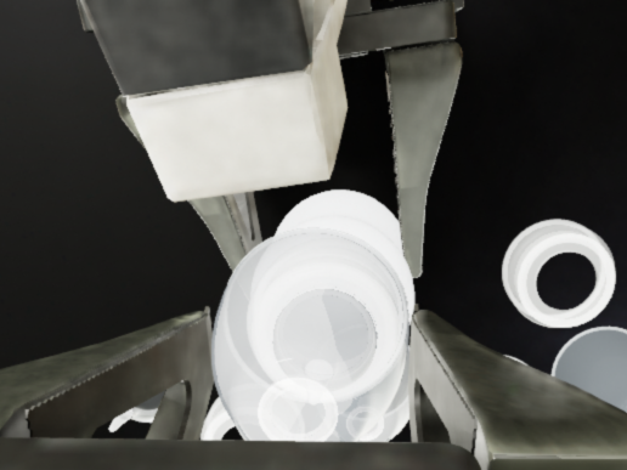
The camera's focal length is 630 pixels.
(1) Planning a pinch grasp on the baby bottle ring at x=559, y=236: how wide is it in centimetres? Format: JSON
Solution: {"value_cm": 4}
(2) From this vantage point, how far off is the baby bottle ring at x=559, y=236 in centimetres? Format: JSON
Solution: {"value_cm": 24}
